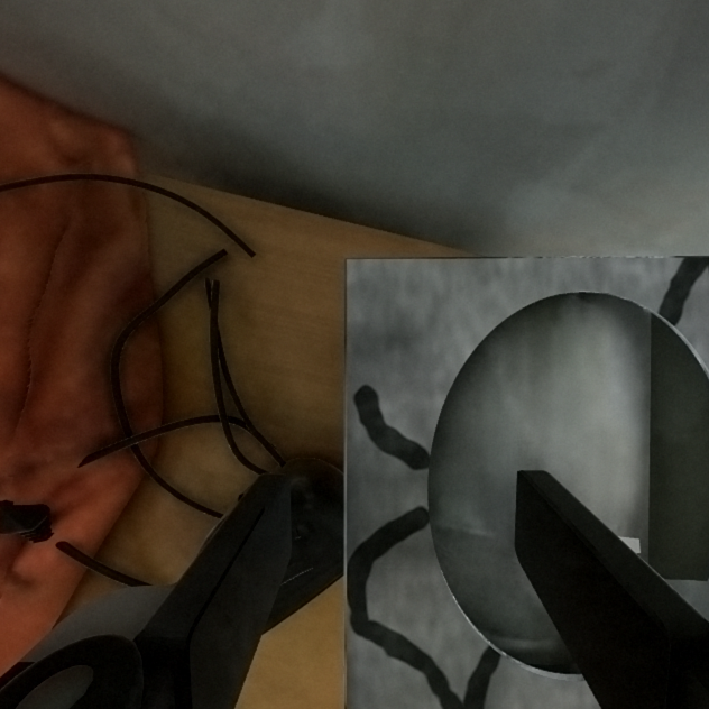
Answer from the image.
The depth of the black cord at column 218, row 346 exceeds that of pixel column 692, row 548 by 3.6 in.
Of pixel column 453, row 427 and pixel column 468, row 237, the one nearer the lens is pixel column 453, row 427.
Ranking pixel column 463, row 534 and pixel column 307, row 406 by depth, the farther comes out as pixel column 307, row 406.
